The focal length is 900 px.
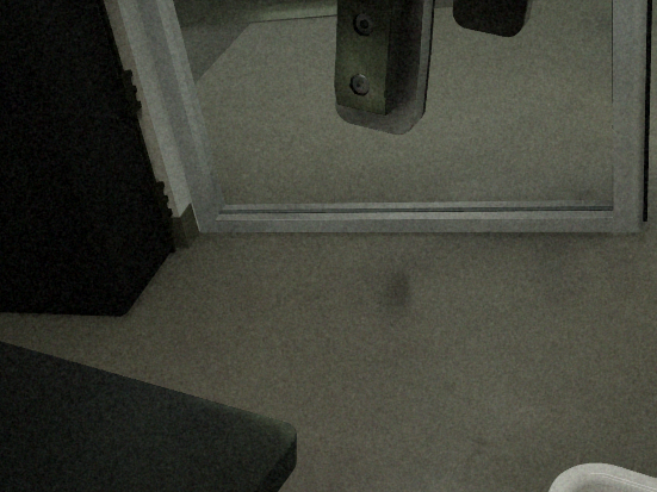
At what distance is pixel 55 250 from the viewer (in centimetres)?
205.4

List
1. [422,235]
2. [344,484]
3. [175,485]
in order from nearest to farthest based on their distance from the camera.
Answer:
[175,485], [344,484], [422,235]

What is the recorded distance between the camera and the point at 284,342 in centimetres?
195.7

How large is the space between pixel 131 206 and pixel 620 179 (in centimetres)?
113.3

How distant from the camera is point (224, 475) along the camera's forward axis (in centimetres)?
53.7

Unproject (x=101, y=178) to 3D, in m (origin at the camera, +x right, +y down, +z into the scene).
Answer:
(-0.510, -0.153, 2.008)

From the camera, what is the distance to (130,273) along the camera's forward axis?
2.134 meters

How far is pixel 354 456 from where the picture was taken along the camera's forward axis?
1637mm

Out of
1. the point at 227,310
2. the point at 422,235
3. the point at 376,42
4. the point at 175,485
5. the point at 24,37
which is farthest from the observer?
the point at 422,235

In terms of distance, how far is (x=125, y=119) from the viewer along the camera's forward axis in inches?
82.86

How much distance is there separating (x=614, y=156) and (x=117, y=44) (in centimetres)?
115.8

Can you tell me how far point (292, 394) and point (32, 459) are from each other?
124.7 cm

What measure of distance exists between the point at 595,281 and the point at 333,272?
60.1 cm

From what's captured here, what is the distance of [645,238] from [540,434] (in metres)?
0.670

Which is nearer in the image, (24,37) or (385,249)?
(24,37)

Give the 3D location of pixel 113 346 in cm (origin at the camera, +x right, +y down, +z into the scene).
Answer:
(-49.2, 23.0, 204.9)

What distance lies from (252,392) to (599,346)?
698 mm

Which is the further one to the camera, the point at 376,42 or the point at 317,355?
the point at 317,355

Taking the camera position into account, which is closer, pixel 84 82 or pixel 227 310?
pixel 84 82

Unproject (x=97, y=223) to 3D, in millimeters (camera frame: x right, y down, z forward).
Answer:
(-518, -51, 1995)

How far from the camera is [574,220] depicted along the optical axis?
2.118 m

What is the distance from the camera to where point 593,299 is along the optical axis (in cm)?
191.0

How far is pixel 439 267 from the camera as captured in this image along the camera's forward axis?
210.3 cm
